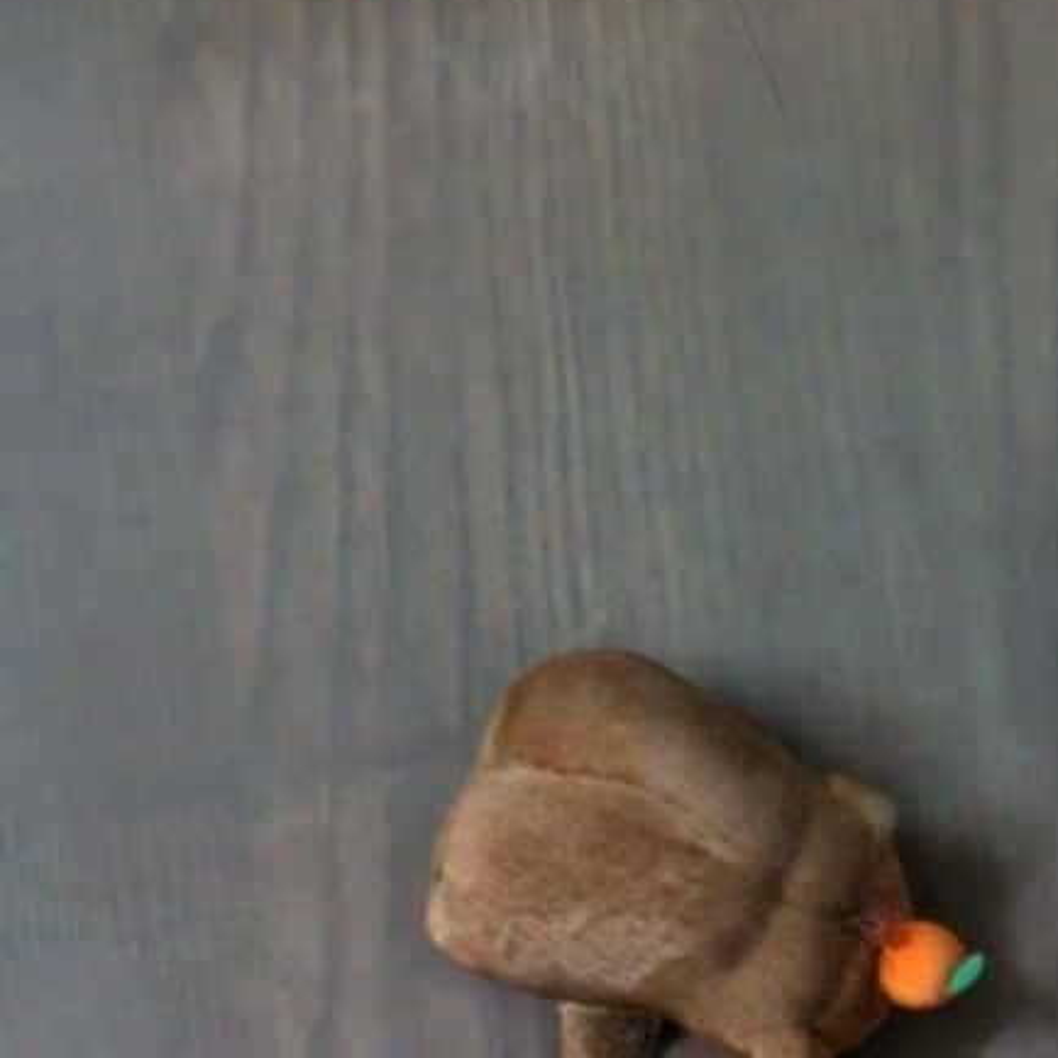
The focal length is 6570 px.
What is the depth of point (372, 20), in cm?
164.1
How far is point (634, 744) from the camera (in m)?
1.515
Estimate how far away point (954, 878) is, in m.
1.589
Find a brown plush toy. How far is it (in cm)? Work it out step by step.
Position in the image: (783, 888)
Edge pixels: (466, 779), (888, 1010)
Apparent span = sqrt((888 - 466)^2 + (1010 - 779)^2) = 481 px
True span ≈ 11.4 cm
Distance = focal length * true span / apparent span = 6570 * 11.4 / 481 = 155.7 cm
